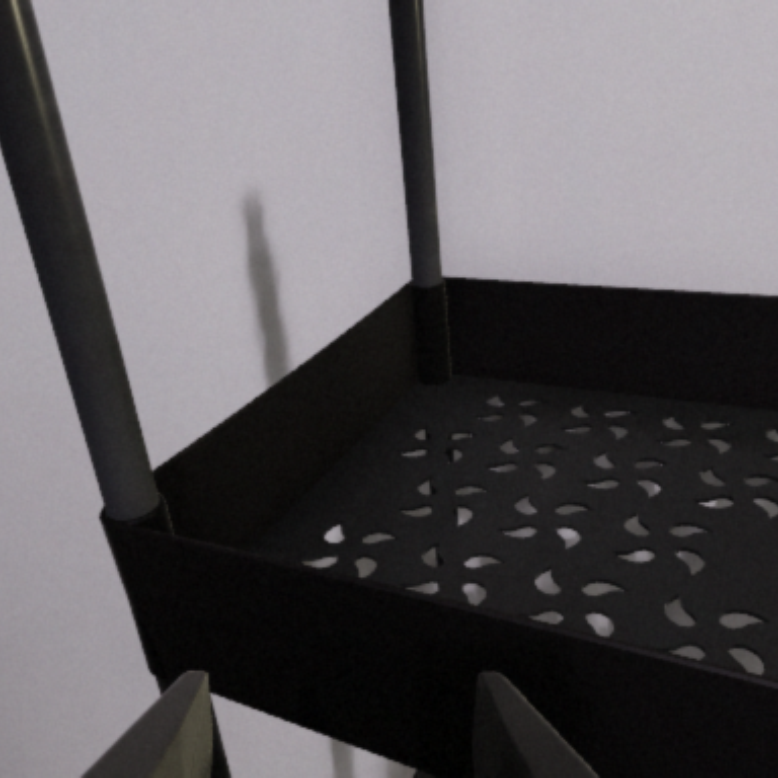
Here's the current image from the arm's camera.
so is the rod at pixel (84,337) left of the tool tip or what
yes

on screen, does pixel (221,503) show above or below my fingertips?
above

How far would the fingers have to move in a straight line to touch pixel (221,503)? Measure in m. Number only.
0.129

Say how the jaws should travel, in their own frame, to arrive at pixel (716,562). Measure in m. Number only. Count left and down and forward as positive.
[-0.101, 0.045, 0.098]

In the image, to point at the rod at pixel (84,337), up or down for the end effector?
up

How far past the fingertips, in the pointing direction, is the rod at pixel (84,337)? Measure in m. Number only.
0.076

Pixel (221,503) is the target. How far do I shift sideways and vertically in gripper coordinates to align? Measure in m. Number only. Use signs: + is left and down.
[0.037, 0.038]

